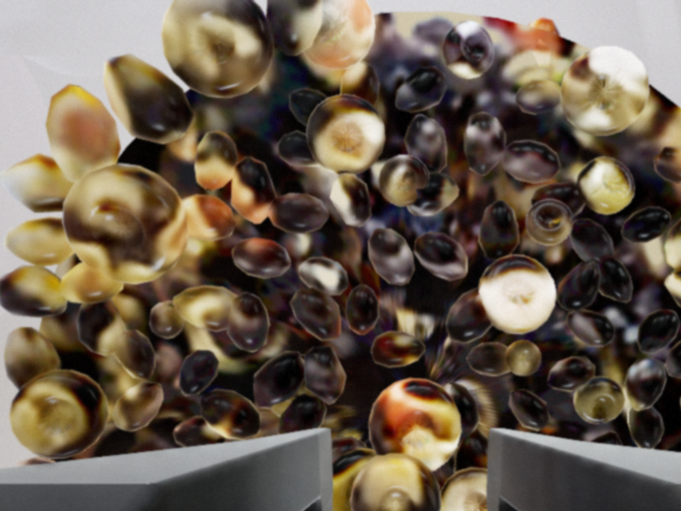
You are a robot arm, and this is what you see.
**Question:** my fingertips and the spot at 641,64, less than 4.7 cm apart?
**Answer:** No

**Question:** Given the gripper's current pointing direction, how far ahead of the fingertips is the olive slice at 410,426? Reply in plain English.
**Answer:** To be level with the olive slice at 410,426, the gripper must still advance 1.1 cm.

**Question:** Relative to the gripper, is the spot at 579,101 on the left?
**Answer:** No

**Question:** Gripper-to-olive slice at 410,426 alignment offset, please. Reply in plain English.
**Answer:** The in-plane displacement between the gripper axis and the olive slice at 410,426 amounts to 0.0 cm to the right and 0.2 cm up.

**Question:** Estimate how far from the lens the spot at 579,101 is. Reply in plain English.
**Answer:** In this image, the depth of the spot at 579,101 is roughly 13.9 cm.

